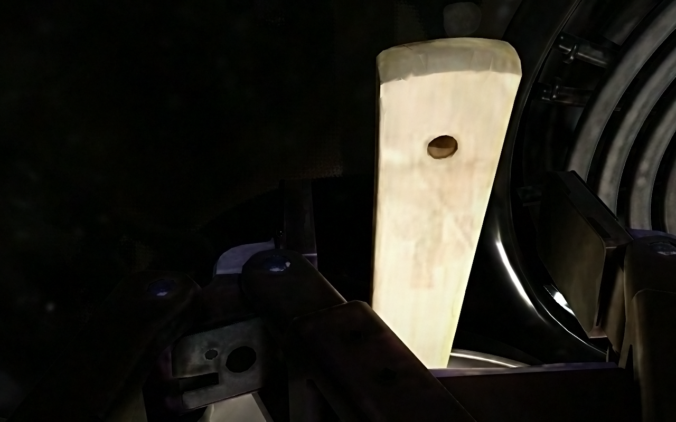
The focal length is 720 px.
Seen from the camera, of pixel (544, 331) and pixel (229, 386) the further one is pixel (544, 331).
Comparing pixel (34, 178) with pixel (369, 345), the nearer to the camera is pixel (369, 345).
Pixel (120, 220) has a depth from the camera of 25.1 cm.
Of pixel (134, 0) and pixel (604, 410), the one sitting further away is pixel (134, 0).
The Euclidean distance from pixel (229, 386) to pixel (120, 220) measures 14.3 cm.
